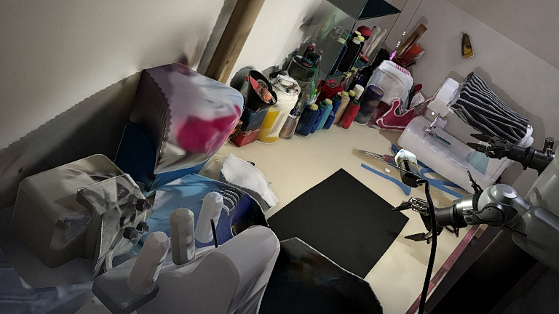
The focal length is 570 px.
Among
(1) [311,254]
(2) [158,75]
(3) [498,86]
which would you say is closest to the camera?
(2) [158,75]

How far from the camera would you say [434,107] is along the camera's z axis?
208.5 centimetres

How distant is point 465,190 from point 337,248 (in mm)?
777

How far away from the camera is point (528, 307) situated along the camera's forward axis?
233.4 centimetres

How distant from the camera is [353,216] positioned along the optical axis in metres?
1.659

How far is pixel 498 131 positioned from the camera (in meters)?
1.965

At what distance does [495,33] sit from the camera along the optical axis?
2.078 metres

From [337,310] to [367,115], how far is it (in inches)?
39.78

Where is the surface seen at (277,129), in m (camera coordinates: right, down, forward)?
(-0.006, -0.086, 1.772)

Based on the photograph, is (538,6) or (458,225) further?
(538,6)

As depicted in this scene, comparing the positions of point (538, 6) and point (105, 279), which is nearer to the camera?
point (105, 279)

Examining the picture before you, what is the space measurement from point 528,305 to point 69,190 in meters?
1.952

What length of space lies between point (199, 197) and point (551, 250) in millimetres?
819

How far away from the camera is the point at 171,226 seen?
0.983 metres

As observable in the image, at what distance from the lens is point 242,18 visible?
1.353 meters

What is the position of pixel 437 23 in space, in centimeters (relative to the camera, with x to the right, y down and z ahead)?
(59.9, -50.8, 218.2)

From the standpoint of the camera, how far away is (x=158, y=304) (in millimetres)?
1028
